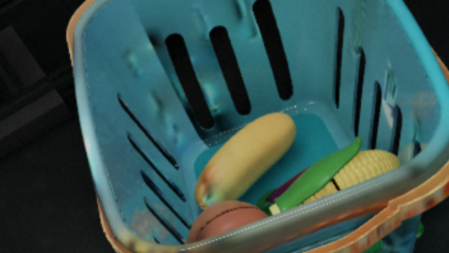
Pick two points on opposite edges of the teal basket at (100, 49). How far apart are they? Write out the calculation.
Real size: about 19.0 cm
Edges: (103, 228), (422, 30)
Size in the image = sqrt((422 - 103)^2 + (228 - 30)^2) = 375 px
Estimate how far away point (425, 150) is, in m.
0.392
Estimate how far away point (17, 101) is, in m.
0.712
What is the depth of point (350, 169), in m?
0.485
